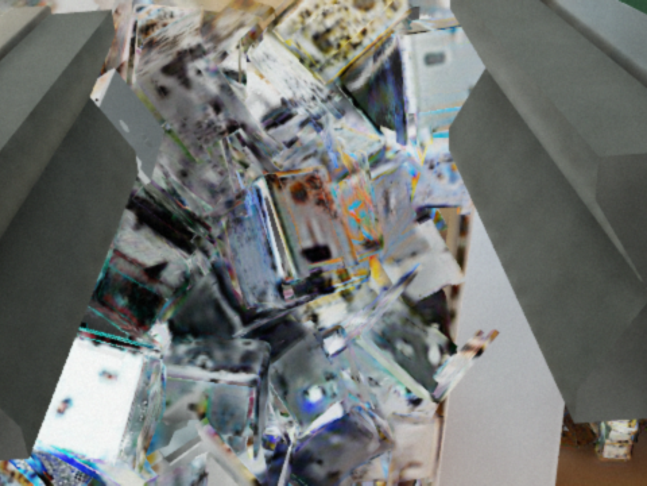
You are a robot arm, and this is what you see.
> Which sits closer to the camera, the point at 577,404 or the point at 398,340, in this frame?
the point at 577,404
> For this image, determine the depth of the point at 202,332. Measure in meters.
0.287 m
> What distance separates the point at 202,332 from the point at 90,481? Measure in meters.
0.058 m
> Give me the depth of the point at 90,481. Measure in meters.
0.262 m
